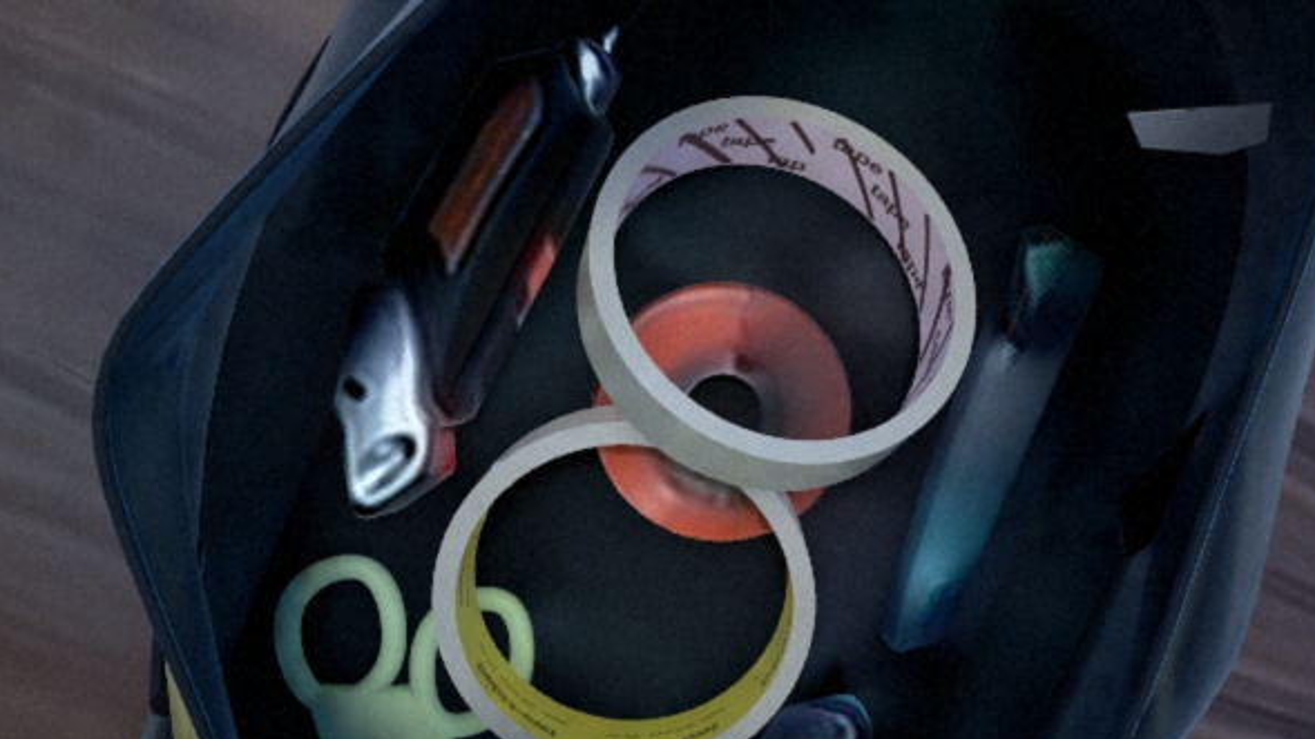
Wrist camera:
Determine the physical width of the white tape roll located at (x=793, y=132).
9.5 cm.
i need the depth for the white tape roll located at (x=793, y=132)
29.5 cm.
